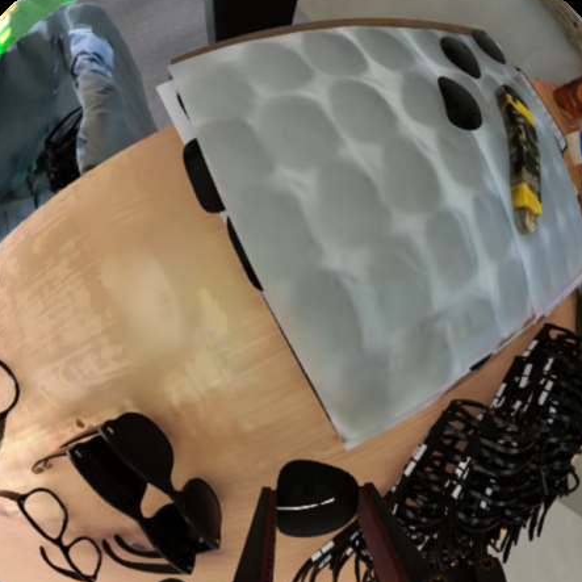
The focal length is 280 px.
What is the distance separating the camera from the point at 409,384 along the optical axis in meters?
0.171

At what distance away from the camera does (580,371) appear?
0.570 ft

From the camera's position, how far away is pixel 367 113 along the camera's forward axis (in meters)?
0.163

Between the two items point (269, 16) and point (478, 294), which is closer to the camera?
point (478, 294)

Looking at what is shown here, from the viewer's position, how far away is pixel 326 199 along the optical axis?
0.160 meters

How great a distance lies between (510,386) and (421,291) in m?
0.192

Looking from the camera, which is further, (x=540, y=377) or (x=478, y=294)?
(x=540, y=377)

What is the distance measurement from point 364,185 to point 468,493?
0.288 metres

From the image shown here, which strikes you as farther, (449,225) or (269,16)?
(269,16)

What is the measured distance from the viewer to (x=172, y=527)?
15.5cm

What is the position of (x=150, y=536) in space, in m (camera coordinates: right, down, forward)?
(-0.104, 0.177, 0.132)

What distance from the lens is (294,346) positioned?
159 millimetres

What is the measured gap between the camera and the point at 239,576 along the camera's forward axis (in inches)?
2.33

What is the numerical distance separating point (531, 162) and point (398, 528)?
289 millimetres

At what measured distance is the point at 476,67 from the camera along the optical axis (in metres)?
0.177

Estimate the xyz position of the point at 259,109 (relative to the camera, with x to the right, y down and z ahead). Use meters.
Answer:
(-0.020, -0.115, 0.153)

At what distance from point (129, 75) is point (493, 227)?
554mm
